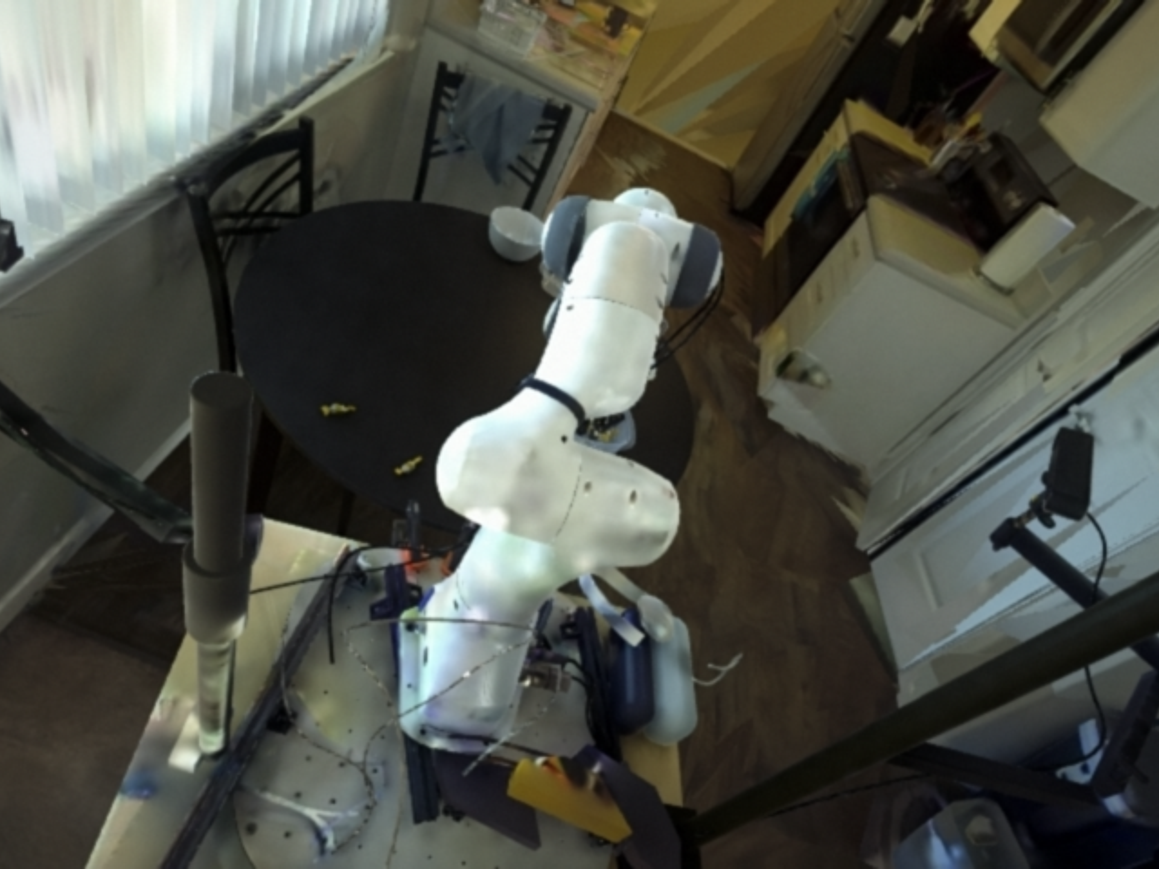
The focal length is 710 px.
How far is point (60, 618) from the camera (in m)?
1.604
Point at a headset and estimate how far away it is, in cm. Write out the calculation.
Position in the image: (634, 643)
Edge pixels: (626, 577), (668, 745)
Size in the image = sqrt((668 - 626)**2 + (745 - 577)**2) = 173 px
Actual size ~ 23.4 cm
Distance = focal length * actual size / size in the image = 710 * 23.4 / 173 = 96.0 cm
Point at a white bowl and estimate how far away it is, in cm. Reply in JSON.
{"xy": [515, 236], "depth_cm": 191.8}
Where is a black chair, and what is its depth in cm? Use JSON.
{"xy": [305, 154], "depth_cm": 171.7}
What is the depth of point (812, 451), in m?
3.119
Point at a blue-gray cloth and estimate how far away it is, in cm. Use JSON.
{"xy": [498, 120], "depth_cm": 235.5}
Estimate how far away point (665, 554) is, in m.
2.404
